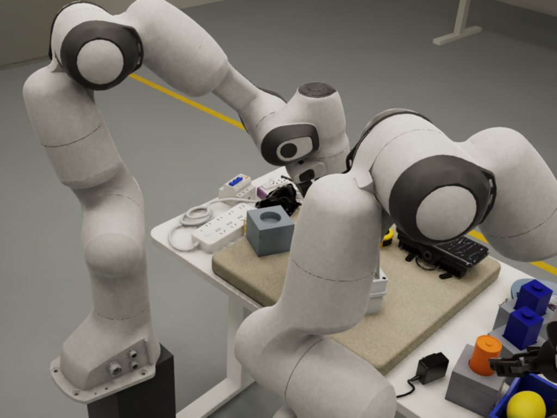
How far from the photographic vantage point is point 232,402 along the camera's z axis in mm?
2231

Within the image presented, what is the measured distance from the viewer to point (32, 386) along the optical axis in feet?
7.35

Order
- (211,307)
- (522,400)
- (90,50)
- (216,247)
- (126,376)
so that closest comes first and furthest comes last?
(90,50) → (522,400) → (126,376) → (216,247) → (211,307)

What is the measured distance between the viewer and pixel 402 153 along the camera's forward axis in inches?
29.44

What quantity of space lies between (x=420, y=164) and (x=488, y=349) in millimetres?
687

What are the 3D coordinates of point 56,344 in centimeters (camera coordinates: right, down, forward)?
(-79.7, 48.8, 240.9)

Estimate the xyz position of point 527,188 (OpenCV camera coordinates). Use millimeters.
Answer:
(289, -24, 777)

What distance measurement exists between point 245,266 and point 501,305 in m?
0.59

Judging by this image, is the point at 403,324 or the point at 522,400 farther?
the point at 403,324

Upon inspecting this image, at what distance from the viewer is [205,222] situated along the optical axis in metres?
1.82

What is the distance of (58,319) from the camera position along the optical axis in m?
2.52

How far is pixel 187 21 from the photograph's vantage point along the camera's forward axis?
1082mm

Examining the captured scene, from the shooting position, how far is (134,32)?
1013 millimetres

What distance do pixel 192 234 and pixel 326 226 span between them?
1.00 metres

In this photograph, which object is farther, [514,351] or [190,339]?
[190,339]

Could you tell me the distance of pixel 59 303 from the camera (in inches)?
102.20

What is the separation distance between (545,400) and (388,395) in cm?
61.1
